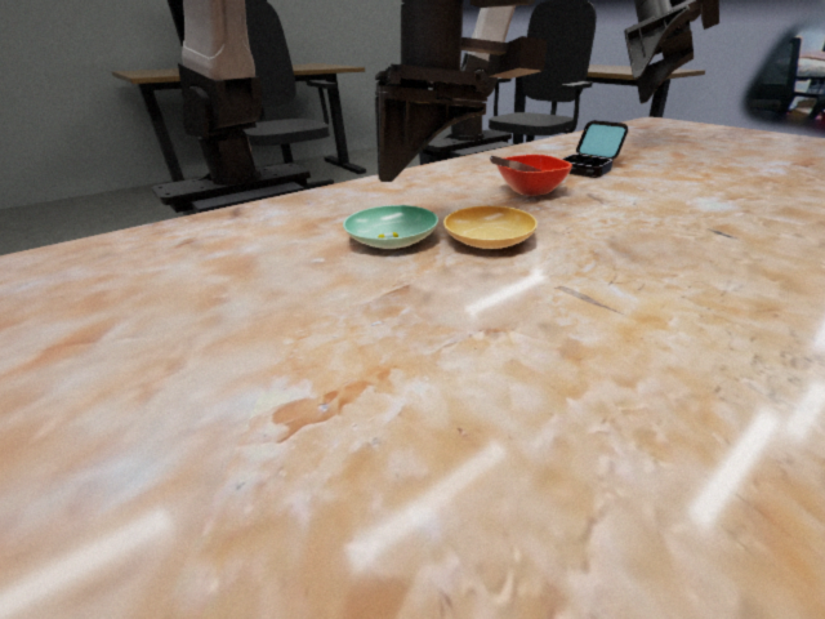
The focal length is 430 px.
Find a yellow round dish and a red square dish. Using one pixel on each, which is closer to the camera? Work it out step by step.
Yellow round dish: pixel (472, 225), depth ≈ 48.8 cm
Red square dish: pixel (526, 182), depth ≈ 56.5 cm
Comparison: 48.8 < 56.5
Closer to the camera: yellow round dish
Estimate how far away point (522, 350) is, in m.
0.303
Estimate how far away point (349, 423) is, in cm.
24.5
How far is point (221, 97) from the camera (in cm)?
53.0
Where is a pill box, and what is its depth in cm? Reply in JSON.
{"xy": [600, 156], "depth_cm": 71.6}
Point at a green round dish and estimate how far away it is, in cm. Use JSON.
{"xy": [393, 216], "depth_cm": 50.0}
